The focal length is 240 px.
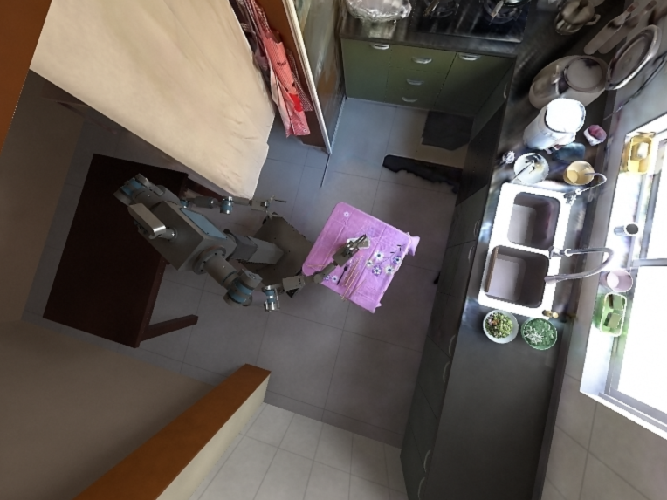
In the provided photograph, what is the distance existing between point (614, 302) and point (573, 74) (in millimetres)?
1335

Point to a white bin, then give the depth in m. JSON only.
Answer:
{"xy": [544, 133], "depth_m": 1.452}

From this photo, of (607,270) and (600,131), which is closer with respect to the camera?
(607,270)

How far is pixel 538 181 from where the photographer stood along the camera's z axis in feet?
5.181

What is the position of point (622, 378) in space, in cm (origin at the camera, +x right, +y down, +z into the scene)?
(149.3, 66.8, 127.5)

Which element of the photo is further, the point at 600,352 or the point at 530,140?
the point at 530,140

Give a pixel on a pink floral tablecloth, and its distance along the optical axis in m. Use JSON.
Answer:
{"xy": [395, 241], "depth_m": 1.769}

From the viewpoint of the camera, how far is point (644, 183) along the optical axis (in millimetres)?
1378

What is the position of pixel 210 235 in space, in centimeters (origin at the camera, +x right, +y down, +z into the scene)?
(-57.1, -6.8, 112.6)

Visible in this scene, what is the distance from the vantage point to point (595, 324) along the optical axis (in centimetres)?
136.2

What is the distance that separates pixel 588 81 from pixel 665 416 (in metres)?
1.761

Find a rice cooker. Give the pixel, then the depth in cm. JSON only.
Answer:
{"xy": [625, 64], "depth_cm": 133.0}

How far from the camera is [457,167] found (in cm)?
249.2

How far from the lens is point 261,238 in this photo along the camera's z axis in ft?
7.634

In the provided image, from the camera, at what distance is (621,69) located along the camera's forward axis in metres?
1.349

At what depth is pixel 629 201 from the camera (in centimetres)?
139.9

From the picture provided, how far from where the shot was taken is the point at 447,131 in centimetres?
253.5

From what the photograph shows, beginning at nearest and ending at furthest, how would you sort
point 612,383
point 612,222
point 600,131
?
1. point 612,383
2. point 612,222
3. point 600,131

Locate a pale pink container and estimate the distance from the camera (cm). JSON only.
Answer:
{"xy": [616, 282], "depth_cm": 136.8}

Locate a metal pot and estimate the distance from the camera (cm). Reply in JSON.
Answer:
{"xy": [562, 23], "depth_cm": 161.7}

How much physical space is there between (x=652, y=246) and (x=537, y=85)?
1.135 meters

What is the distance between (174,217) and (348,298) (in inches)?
46.47
